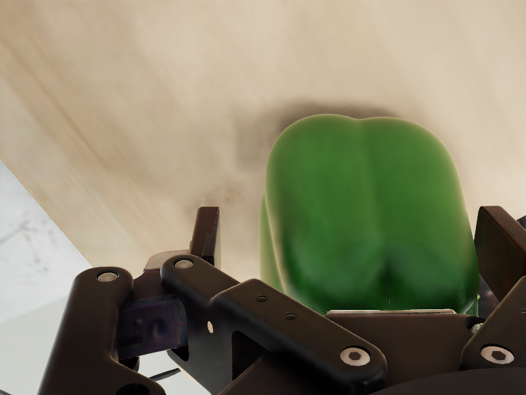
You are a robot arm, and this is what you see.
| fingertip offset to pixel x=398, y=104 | Right by 2.1 centimeters, up by 3.5 centimeters and forward by 2.3 centimeters. |
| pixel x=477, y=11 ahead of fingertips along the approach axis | 2.3 centimeters. |
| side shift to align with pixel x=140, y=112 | Left by 7.3 centimeters. |
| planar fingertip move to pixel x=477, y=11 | Right by 4.5 centimeters and up by 6.8 centimeters. |
